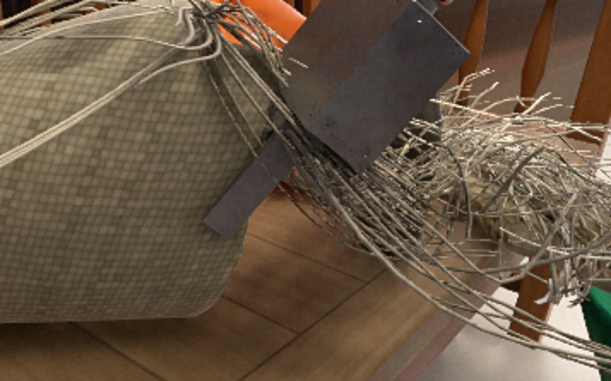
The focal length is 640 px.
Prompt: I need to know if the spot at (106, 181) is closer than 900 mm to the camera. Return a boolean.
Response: True

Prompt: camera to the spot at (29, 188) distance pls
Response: 384 mm.

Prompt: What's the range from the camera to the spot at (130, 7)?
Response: 447 mm.

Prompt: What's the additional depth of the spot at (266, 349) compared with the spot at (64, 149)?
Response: 107 mm.

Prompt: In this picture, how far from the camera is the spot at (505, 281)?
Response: 393 mm.

